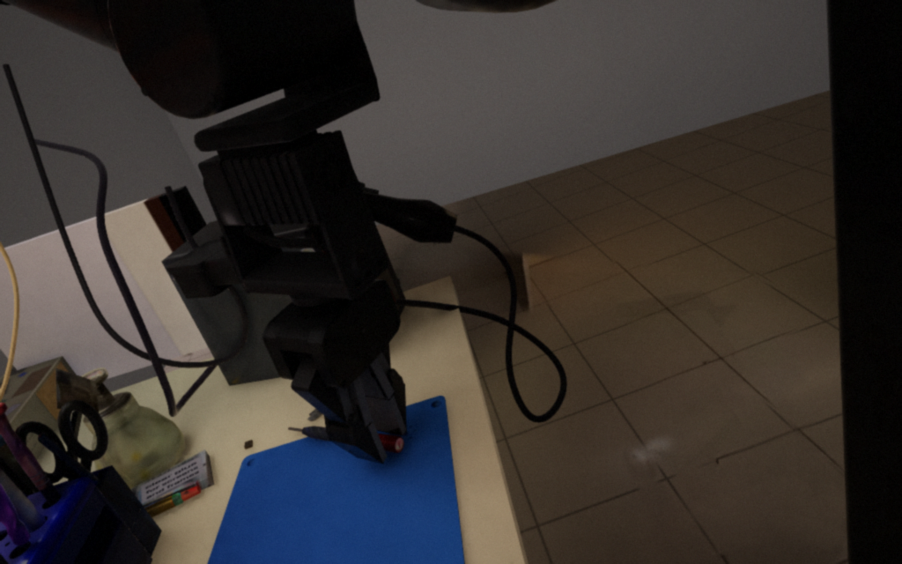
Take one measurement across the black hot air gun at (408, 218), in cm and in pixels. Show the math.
True size ≈ 4.1 cm
Endpoints: (406, 235), (411, 199)
Size in pixels = √((411 - 406)² + (235 - 199)²) = 36 px
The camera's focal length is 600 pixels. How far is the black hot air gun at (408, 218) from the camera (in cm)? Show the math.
Distance from the camera = focal length · true size / size in pixels = 600 · 4.1 / 36 = 68.3 cm
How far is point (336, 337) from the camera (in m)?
0.385
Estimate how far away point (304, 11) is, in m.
0.326
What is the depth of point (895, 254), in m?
0.284
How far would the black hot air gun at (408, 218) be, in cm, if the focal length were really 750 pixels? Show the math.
Distance from the camera = focal length · true size / size in pixels = 750 · 4.1 / 36 = 85.4 cm
